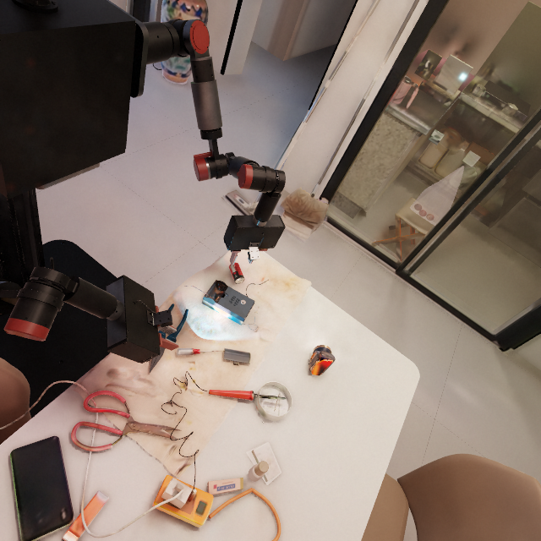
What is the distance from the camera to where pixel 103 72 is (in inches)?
29.46

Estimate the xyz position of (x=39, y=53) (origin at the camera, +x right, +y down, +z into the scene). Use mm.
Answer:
(-368, -345, 623)

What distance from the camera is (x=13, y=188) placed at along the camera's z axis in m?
0.745

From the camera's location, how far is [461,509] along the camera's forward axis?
1.104m

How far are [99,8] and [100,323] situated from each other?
102.8cm

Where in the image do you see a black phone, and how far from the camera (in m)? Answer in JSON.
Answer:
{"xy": [35, 507], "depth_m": 0.682}

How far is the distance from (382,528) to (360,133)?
1991mm

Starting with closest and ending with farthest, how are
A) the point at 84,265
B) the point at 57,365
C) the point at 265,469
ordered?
1. the point at 265,469
2. the point at 57,365
3. the point at 84,265

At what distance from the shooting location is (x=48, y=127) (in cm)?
72.3

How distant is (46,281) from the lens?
57.0 centimetres

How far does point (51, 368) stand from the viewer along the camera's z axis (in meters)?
1.279

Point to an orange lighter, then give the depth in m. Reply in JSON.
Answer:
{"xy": [102, 497], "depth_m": 0.722}

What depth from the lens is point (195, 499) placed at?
75.5cm

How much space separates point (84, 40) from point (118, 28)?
7.5cm

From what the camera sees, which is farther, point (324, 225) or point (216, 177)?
point (324, 225)

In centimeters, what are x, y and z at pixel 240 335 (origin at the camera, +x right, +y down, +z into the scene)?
(-8.1, 17.4, 105.2)

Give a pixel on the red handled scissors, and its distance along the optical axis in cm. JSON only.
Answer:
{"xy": [162, 431], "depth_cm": 82.9}

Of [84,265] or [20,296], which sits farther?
[84,265]

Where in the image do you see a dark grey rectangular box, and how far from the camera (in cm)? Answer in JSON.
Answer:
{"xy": [240, 303], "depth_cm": 107.7}

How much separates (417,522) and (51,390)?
1.219m

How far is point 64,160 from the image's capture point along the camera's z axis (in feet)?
2.640
